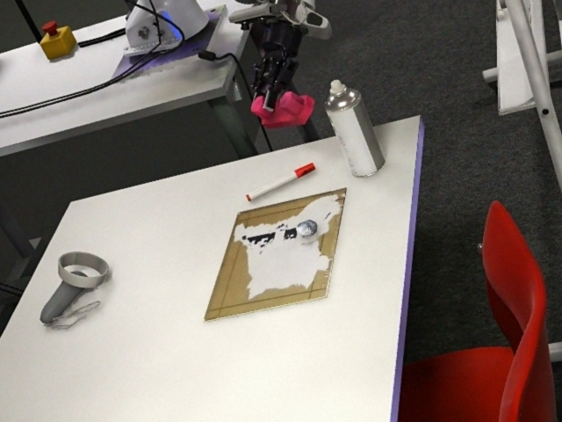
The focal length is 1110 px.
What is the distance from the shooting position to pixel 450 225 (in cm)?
299.6

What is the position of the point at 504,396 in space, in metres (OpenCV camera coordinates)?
(0.286, 0.237, 1.415)

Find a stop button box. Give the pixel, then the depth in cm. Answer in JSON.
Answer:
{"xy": [62, 45], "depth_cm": 292.4}

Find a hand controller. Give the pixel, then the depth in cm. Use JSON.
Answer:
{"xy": [74, 282], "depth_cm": 193.3}

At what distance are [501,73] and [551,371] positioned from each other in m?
0.788

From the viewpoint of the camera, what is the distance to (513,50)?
2.247 metres

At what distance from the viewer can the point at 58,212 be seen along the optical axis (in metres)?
3.926

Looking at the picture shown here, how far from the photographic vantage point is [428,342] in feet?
8.702

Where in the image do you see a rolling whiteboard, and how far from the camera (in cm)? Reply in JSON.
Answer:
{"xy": [523, 90], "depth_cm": 210.7}

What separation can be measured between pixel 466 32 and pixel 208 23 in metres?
1.437

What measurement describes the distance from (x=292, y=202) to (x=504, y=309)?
0.412m

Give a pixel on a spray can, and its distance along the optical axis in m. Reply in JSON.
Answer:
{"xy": [368, 151], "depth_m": 1.907}

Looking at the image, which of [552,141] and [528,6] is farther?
[528,6]

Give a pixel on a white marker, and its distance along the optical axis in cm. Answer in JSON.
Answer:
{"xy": [269, 188], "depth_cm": 200.7}

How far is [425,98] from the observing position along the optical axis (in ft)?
11.823

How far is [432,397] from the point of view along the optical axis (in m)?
1.883

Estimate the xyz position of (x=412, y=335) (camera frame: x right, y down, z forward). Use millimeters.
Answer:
(319, 302, 2694)

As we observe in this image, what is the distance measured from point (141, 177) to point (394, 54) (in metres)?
0.999

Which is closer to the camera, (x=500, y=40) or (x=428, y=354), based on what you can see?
(x=500, y=40)

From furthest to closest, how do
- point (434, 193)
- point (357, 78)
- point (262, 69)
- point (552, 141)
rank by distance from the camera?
point (357, 78) > point (434, 193) > point (262, 69) > point (552, 141)

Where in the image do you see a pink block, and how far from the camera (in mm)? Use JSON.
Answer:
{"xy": [293, 107], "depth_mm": 2070}

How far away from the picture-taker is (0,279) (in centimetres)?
368.9

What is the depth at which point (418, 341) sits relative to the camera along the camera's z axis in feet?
8.752
